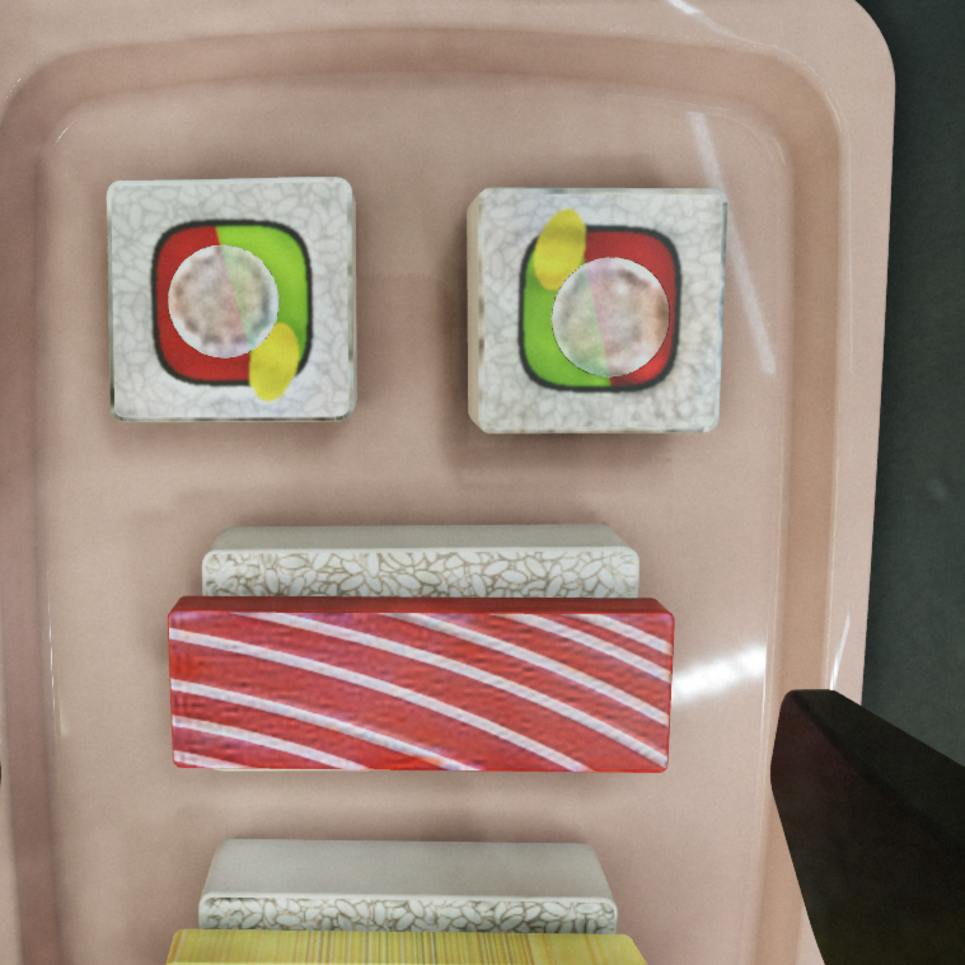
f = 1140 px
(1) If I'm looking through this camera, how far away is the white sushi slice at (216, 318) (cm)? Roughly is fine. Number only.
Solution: 17
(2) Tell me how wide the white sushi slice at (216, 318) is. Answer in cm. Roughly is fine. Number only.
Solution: 4
